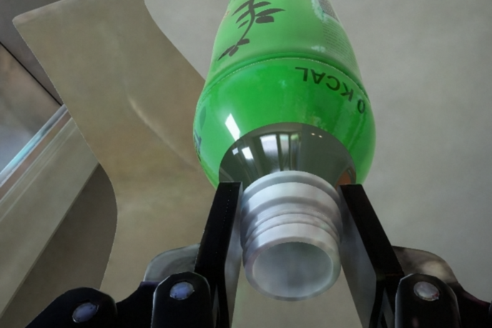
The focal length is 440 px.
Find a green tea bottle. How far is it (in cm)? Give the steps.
Pixel: (289, 60)
Endpoints: (198, 161), (371, 107)
Apparent size = √((371 - 198)² + (161 - 107)²) = 181 px
Real size ≈ 6.1 cm
Depth = focal length × real size / apparent size = 440 × 6.1 / 181 = 14.8 cm
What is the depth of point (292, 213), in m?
0.113
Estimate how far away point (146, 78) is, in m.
0.681
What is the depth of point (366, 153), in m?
0.146
